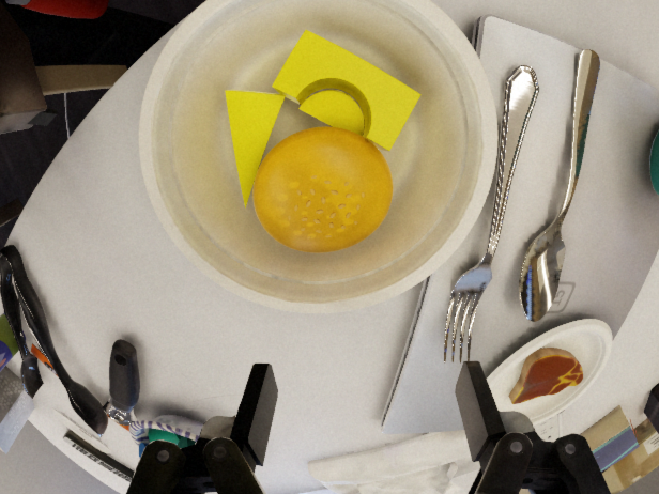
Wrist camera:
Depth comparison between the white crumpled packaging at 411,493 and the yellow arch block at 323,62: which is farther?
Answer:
the white crumpled packaging
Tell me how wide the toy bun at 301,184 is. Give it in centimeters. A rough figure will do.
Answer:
around 7 centimeters
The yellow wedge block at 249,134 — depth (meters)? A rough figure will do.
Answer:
around 0.14 meters
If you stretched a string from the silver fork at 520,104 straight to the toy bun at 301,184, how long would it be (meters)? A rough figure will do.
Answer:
around 0.12 meters
